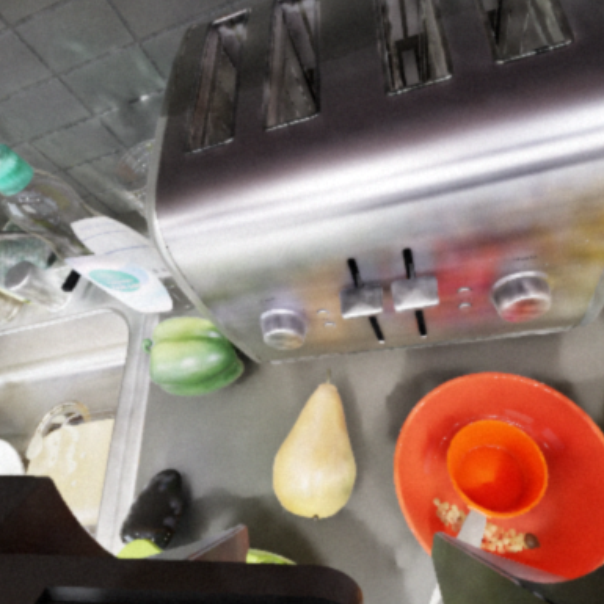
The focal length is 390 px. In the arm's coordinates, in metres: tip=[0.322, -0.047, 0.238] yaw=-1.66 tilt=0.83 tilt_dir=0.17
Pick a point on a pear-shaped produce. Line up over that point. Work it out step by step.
Pear-shaped produce: pixel (303, 485)
Spot straight below the gripper: (404, 514)
Error right in the image ~ -0.064 m
Error up in the image ~ 0.019 m
Image right, in the arm's axes = (cos(yaw), sin(yaw)) = (cos(-1.66), sin(-1.66)) = (-0.089, -0.996)
Image up, in the arm's axes = (-sin(yaw), cos(yaw)) = (0.996, -0.089)
Move = error right * image right + error up * image up = -0.064 * (-0.089, -0.996) + 0.019 * (0.996, -0.089) = (0.025, 0.062) m
Target = tip + move = (0.322, -0.047) + (0.025, 0.062) = (0.347, 0.015) m
Length of the move = sqrt(0.025**2 + 0.062**2) = 0.067 m
Lined up to begin with (within 0.02 m)? 0.067 >= 0.02, so no
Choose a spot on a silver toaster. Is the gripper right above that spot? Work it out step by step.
Silver toaster: pixel (298, 226)
Spot straight below the gripper: (404, 514)
Error right in the image ~ -0.029 m
Error up in the image ~ 0.156 m
Image right, in the arm's axes = (cos(yaw), sin(yaw)) = (cos(-1.66), sin(-1.66)) = (-0.089, -0.996)
Image up, in the arm's axes = (-sin(yaw), cos(yaw)) = (0.996, -0.089)
Move = error right * image right + error up * image up = -0.029 * (-0.089, -0.996) + 0.156 * (0.996, -0.089) = (0.158, 0.015) m
Target = tip + move = (0.322, -0.047) + (0.158, 0.015) = (0.480, -0.032) m
Length of the move = sqrt(0.158**2 + 0.015**2) = 0.159 m
Lined up (within 0.02 m)? 0.159 >= 0.02, so no
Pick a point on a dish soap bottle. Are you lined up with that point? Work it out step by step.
Dish soap bottle: pixel (124, 248)
Spot straight below the gripper: (404, 514)
Error right in the image ~ -0.225 m
Error up in the image ~ 0.215 m
Image right, in the arm's axes = (cos(yaw), sin(yaw)) = (cos(-1.66), sin(-1.66)) = (-0.089, -0.996)
Image up, in the arm's axes = (-sin(yaw), cos(yaw)) = (0.996, -0.089)
Move = error right * image right + error up * image up = -0.225 * (-0.089, -0.996) + 0.215 * (0.996, -0.089) = (0.234, 0.205) m
Target = tip + move = (0.322, -0.047) + (0.234, 0.205) = (0.556, 0.158) m
Length of the move = sqrt(0.234**2 + 0.205**2) = 0.311 m
Lined up (within 0.02 m)? 0.311 >= 0.02, so no
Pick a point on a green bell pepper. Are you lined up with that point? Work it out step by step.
Green bell pepper: pixel (184, 360)
Spot straight below the gripper: (404, 514)
Error right in the image ~ -0.177 m
Error up in the image ~ 0.120 m
Image right, in the arm's axes = (cos(yaw), sin(yaw)) = (cos(-1.66), sin(-1.66)) = (-0.089, -0.996)
Image up, in the arm's axes = (-sin(yaw), cos(yaw)) = (0.996, -0.089)
Move = error right * image right + error up * image up = -0.177 * (-0.089, -0.996) + 0.120 * (0.996, -0.089) = (0.135, 0.166) m
Target = tip + move = (0.322, -0.047) + (0.135, 0.166) = (0.457, 0.119) m
Length of the move = sqrt(0.135**2 + 0.166**2) = 0.214 m
Lined up (within 0.02 m)? 0.214 >= 0.02, so no
